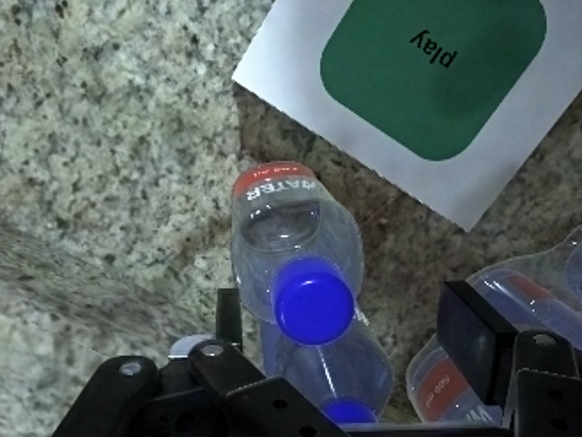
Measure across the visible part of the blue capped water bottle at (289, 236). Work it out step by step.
Actual size ≈ 5.7 cm
Edge pixels: (231, 254), (351, 217)
Size in pixels = sqrt((351 - 231)^2 + (254 - 217)^2) = 126 px
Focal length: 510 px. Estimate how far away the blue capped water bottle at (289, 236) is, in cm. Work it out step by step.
Depth = focal length * actual size / size in pixels = 510 * 5.7 / 126 = 23.1 cm
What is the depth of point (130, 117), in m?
0.339
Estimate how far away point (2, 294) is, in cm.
26.4
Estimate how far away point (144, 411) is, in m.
0.112
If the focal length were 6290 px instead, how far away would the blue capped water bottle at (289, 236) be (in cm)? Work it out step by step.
Depth = focal length * actual size / size in pixels = 6290 * 5.7 / 126 = 284.5 cm
